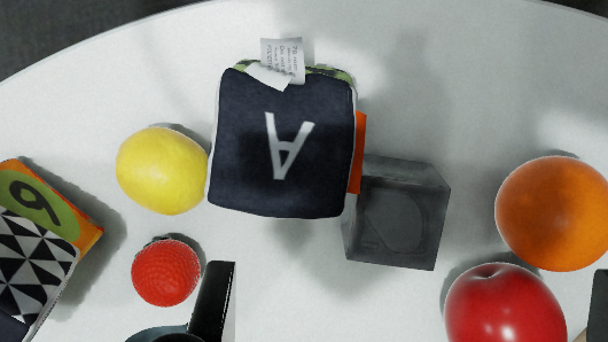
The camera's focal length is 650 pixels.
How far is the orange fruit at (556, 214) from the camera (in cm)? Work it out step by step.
True span ≈ 6.9 cm
Endpoints: (556, 156), (556, 271)
Apparent span = 271 - 156 = 115 px
Depth = focal length * true span / apparent span = 650 * 6.9 / 115 = 39.0 cm
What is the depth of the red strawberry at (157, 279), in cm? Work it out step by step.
True span ≈ 4.3 cm
Endpoints: (140, 297), (190, 247)
Apparent span = sqrt((190 - 140)^2 + (297 - 247)^2) = 71 px
Depth = focal length * true span / apparent span = 650 * 4.3 / 71 = 39.4 cm
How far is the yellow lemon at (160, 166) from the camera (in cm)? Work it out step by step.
True span ≈ 5.2 cm
Endpoints: (157, 213), (163, 127)
Apparent span = sqrt((163 - 157)^2 + (213 - 127)^2) = 86 px
Depth = focal length * true span / apparent span = 650 * 5.2 / 86 = 39.3 cm
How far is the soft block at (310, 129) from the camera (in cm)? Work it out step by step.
True span ≈ 8.2 cm
Endpoints: (213, 120), (364, 135)
Apparent span = sqrt((364 - 213)^2 + (135 - 120)^2) = 152 px
Depth = focal length * true span / apparent span = 650 * 8.2 / 152 = 35.1 cm
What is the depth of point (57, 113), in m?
0.426
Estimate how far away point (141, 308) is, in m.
0.456
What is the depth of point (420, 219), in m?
0.387
